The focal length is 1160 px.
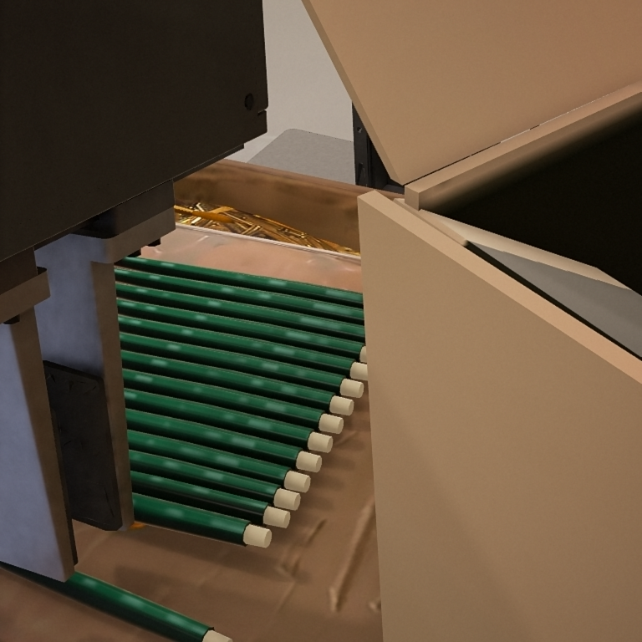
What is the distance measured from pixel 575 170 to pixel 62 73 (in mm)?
109

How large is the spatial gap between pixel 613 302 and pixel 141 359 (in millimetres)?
226

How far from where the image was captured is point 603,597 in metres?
0.15

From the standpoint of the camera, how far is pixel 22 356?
0.25m

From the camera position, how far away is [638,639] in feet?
0.49

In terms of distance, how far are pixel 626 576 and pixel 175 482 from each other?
197mm

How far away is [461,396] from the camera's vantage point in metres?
0.16

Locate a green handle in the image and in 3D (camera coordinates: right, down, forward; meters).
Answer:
(207, 526), at (-0.030, 0.055, 0.308)

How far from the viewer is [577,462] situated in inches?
5.79

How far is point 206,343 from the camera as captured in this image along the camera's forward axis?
1.250 ft

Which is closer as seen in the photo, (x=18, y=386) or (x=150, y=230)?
(x=18, y=386)

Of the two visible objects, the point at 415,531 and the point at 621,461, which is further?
the point at 415,531

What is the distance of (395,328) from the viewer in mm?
172

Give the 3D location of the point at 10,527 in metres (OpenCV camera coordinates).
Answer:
(-0.075, 0.050, 0.281)

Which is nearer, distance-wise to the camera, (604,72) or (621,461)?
(621,461)

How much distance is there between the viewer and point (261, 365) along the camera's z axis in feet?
1.20

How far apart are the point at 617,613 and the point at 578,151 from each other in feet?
0.24

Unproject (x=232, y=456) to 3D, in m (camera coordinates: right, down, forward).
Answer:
(-0.025, 0.039, 0.333)
